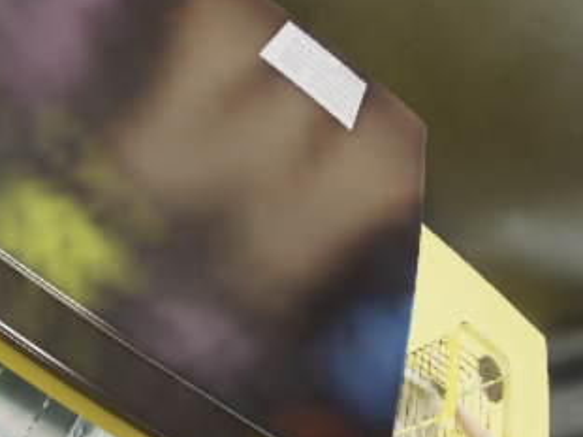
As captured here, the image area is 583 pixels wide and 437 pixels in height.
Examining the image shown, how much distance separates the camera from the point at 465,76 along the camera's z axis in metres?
0.538

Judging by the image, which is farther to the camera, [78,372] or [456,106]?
[456,106]

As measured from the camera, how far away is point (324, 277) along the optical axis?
0.527 ft

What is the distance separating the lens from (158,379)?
0.109 m

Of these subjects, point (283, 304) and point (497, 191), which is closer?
point (283, 304)

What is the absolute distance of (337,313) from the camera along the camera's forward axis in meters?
0.156

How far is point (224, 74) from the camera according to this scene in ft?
0.615

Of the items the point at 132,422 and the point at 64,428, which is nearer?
the point at 132,422

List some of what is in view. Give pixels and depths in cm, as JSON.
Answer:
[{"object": "silver wire basket", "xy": [420, 415], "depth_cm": 44.3}]

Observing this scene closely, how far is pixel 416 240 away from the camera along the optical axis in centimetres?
21.0

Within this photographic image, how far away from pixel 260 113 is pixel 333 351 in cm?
8.9

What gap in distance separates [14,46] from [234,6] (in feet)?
0.384

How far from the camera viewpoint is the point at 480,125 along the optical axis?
57.1cm

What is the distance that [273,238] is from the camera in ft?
0.509

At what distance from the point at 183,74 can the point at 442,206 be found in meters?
0.539

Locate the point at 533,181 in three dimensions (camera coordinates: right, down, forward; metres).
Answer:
(0.292, -0.045, 0.578)

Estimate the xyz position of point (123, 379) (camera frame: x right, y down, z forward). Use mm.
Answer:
(-35, 35, 103)

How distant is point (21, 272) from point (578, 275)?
2.164ft
